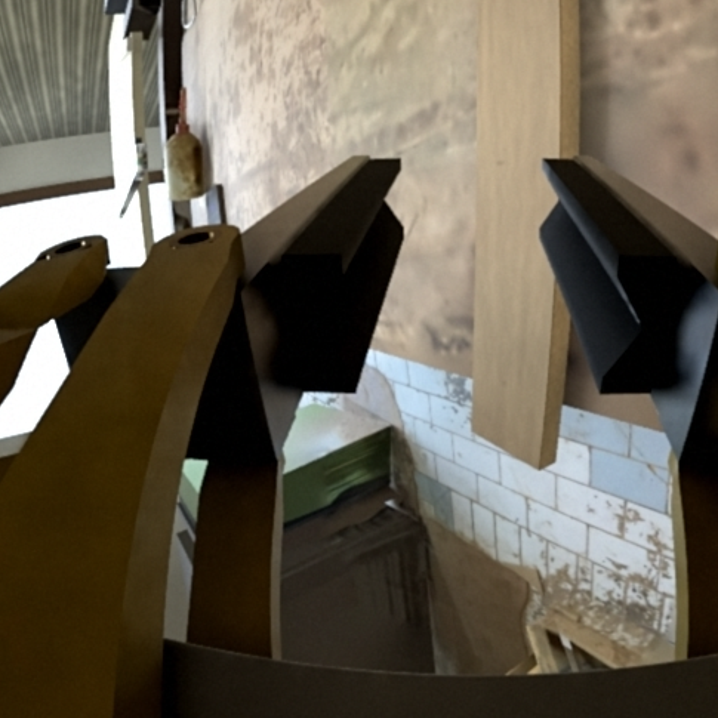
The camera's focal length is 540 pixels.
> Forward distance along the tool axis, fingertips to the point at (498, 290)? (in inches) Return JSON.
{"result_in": 5.1}
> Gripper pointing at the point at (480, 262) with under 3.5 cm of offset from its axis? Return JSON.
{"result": false}
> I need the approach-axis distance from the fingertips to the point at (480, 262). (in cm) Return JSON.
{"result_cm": 14.3}
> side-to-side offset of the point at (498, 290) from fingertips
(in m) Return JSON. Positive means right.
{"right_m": 0.018}
